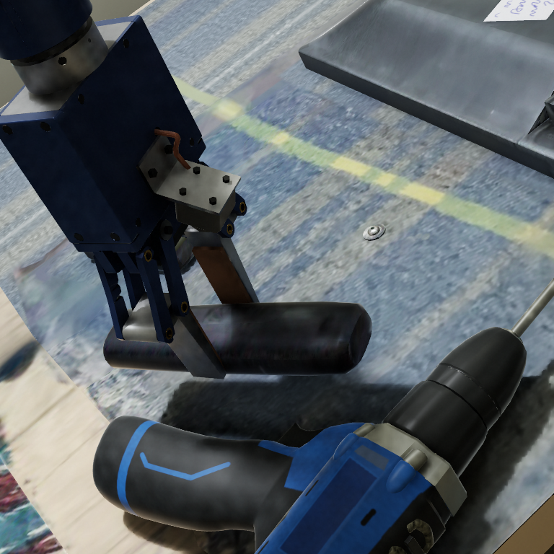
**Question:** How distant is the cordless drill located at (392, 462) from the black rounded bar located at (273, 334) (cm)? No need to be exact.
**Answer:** About 11 cm

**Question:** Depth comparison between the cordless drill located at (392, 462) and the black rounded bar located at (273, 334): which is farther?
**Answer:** The black rounded bar

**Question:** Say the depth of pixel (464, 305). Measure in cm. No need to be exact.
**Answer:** About 59 cm

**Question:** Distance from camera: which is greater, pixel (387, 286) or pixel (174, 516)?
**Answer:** Pixel (387, 286)

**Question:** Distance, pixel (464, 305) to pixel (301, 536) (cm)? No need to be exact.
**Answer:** About 20 cm

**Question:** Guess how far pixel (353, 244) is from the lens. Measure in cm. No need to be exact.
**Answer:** About 68 cm

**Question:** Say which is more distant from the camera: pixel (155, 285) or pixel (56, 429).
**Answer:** Pixel (56, 429)

